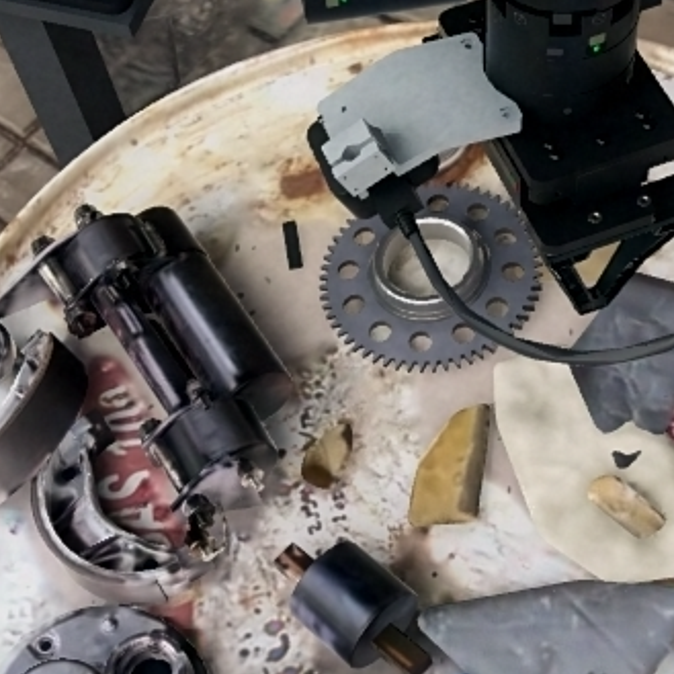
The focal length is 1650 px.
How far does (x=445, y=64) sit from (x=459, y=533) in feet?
0.830

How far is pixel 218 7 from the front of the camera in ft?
7.428

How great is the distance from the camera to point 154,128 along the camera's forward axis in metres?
0.976

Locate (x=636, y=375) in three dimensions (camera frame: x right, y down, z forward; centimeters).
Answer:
(15.0, 2.0, 84.2)

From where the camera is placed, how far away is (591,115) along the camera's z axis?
25.80 inches

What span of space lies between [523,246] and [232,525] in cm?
21.6

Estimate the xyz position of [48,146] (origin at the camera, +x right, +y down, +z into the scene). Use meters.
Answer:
(-0.378, -0.248, 2.174)

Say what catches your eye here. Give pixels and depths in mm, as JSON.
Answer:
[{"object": "toothed metal gear", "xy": [406, 326], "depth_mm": 877}, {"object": "white rag", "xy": [552, 408], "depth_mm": 842}, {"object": "black starter motor", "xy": [80, 265], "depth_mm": 873}, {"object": "grey triangular slab", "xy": [613, 636], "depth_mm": 771}]

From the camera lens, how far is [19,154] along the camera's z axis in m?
2.174

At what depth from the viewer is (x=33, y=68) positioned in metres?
1.144

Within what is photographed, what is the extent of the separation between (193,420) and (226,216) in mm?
172

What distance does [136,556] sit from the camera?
81.7cm

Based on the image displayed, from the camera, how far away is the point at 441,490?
0.824m

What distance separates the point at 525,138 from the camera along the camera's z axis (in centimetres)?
65.3
